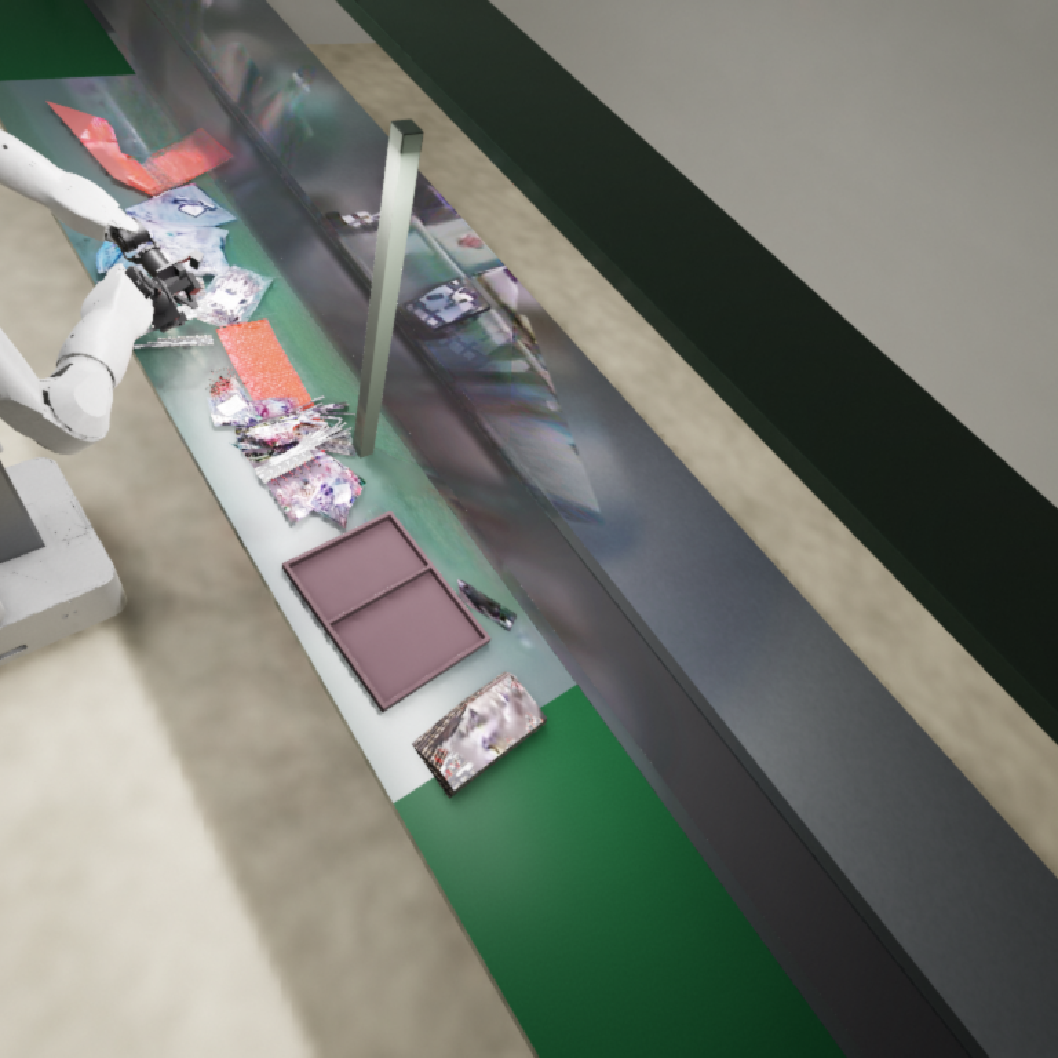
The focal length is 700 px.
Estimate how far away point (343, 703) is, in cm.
142.7
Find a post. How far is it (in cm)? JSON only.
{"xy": [394, 230], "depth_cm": 125.9}
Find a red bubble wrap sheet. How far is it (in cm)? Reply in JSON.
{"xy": [267, 357], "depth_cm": 188.3}
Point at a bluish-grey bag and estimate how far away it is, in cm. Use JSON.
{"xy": [156, 210], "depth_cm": 209.4}
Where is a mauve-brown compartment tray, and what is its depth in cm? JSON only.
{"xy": [371, 620], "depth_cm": 153.8}
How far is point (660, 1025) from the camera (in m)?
1.25
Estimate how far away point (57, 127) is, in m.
2.20
